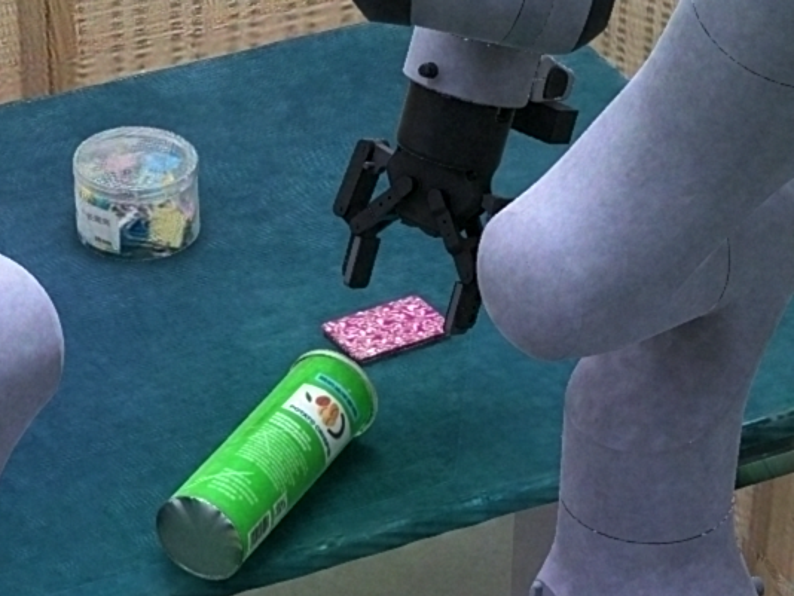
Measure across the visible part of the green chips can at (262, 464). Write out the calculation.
True size ≈ 6.5 cm
Edges: (231, 435), (298, 499)
Size in the image = √((298 − 231)² + (499 − 435)²) = 93 px
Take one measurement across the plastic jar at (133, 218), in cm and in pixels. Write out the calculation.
True size ≈ 9.8 cm
Edges: (77, 220), (199, 217)
Size in the image = √((199 − 77)² + (220 − 217)²) = 122 px
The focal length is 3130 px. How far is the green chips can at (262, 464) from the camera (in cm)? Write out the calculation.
Distance from the camera = focal length × true size / size in the image = 3130 × 6.5 / 93 = 218.8 cm
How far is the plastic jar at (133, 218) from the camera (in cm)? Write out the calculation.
Distance from the camera = focal length × true size / size in the image = 3130 × 9.8 / 122 = 251.4 cm
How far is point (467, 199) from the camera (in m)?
2.141
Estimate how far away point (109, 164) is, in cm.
251.0
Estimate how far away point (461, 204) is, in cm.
214.4
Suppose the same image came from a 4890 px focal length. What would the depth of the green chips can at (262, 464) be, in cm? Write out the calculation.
Distance from the camera = focal length × true size / size in the image = 4890 × 6.5 / 93 = 341.8 cm
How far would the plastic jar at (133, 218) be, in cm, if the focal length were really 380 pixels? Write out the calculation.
Distance from the camera = focal length × true size / size in the image = 380 × 9.8 / 122 = 30.5 cm
